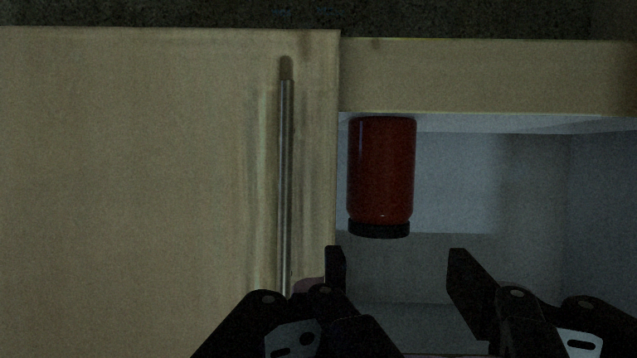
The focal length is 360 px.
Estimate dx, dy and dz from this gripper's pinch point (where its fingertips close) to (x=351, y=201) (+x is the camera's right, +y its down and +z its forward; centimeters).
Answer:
(-0.1, -1.5, 20.7)

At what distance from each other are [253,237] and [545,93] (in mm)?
294

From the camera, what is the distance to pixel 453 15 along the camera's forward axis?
0.59 m

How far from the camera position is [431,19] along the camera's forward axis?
1.949 feet

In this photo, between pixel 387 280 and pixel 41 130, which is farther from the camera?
pixel 387 280

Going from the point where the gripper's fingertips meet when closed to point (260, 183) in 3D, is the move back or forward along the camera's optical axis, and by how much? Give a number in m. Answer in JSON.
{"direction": "forward", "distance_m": 0.157}

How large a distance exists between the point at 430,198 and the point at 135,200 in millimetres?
454

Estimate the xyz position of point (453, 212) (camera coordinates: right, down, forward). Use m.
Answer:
(0.227, 0.057, 0.613)

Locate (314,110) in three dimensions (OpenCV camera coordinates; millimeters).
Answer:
(-3, -60, 319)

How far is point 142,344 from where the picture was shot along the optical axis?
340 millimetres

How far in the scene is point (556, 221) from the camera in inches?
23.97

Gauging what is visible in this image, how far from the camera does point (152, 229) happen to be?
332 millimetres

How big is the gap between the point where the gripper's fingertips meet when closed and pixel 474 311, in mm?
42

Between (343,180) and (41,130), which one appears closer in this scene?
(41,130)

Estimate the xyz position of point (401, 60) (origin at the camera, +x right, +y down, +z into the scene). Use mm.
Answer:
(76, -107, 330)

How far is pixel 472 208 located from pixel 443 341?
22.5 centimetres

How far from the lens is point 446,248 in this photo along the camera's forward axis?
2.029ft

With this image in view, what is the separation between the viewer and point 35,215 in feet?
1.10

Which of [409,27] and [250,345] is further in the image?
[409,27]

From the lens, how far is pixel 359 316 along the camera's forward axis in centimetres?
9.7

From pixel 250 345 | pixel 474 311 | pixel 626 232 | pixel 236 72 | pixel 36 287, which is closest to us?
pixel 250 345

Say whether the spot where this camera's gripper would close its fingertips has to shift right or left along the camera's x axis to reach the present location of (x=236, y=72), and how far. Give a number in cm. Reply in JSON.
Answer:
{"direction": "left", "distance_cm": 10.6}

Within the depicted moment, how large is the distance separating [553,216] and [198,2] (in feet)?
2.27

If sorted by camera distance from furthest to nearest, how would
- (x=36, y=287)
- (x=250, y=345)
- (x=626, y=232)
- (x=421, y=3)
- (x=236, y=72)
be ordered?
(x=421, y=3) → (x=626, y=232) → (x=36, y=287) → (x=236, y=72) → (x=250, y=345)

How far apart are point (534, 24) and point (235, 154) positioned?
1.804 feet

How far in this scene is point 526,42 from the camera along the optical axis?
32.5cm

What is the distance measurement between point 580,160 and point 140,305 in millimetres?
643
